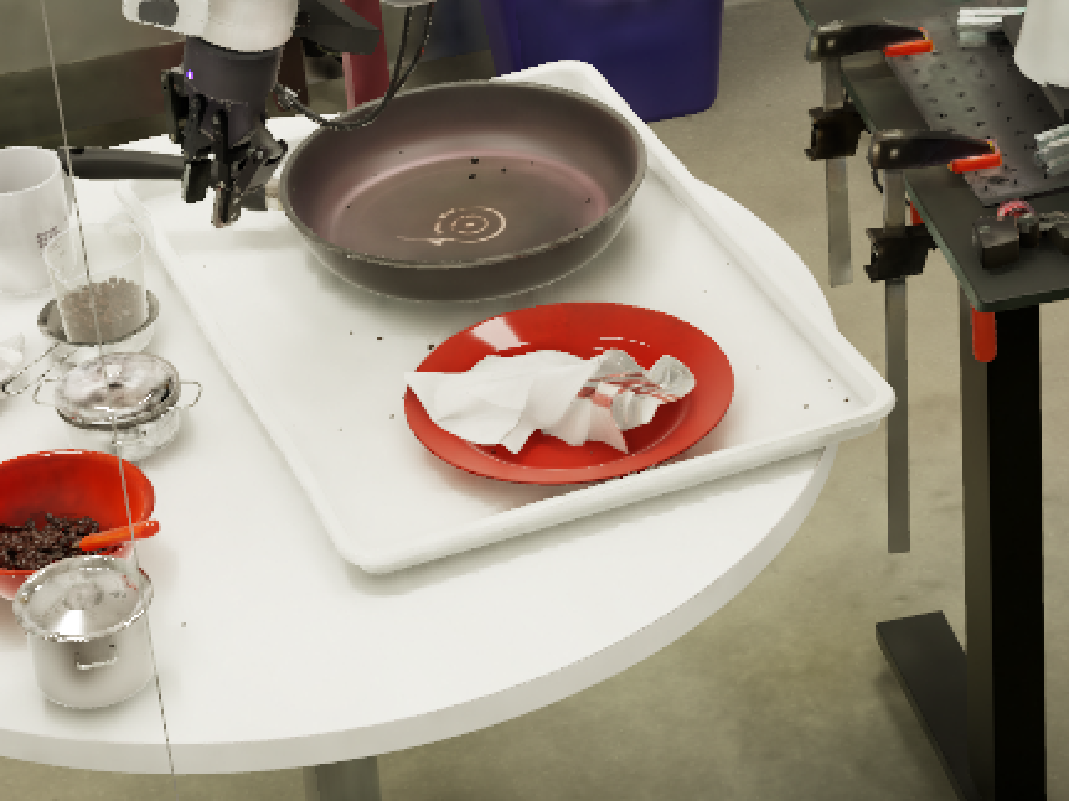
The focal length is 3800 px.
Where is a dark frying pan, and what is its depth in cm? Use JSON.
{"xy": [398, 177], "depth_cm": 329.9}
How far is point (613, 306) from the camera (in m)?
3.049
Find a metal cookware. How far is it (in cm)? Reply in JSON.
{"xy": [105, 586], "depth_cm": 271.8}
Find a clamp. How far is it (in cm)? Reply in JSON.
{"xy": [1020, 224], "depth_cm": 294.7}
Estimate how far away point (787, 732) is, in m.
3.755
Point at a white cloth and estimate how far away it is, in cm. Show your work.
Pixel: (556, 388)
Edge pixels: (419, 401), (674, 401)
Size in pixels = 674 - 419 = 255 px
Actual size: about 20.3 cm
Distance = focal length * actual size / size in pixels = 3800 * 20.3 / 255 = 302.5 cm
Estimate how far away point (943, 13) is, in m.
3.269
